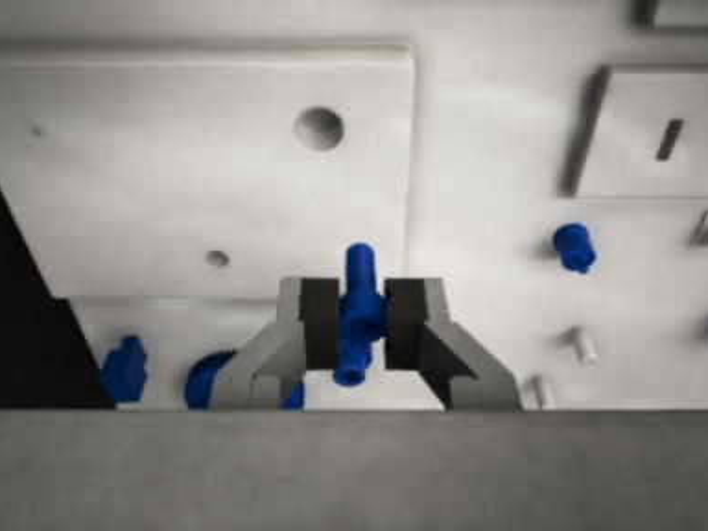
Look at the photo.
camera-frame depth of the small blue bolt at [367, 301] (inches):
5.8
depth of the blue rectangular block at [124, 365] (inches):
11.0
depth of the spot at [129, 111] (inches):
7.9
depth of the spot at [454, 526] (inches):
3.7
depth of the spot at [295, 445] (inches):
4.1
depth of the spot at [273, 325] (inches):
5.4
